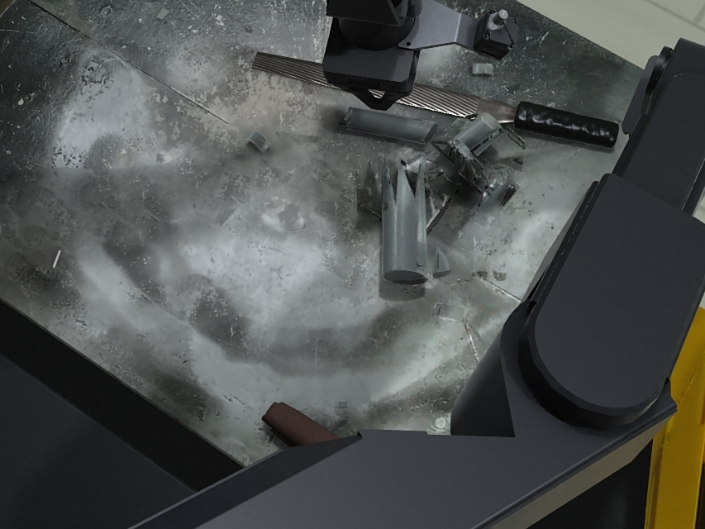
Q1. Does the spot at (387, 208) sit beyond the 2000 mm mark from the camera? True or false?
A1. false

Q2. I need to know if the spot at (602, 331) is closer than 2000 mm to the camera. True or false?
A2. true

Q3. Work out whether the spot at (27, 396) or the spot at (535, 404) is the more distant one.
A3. the spot at (27, 396)

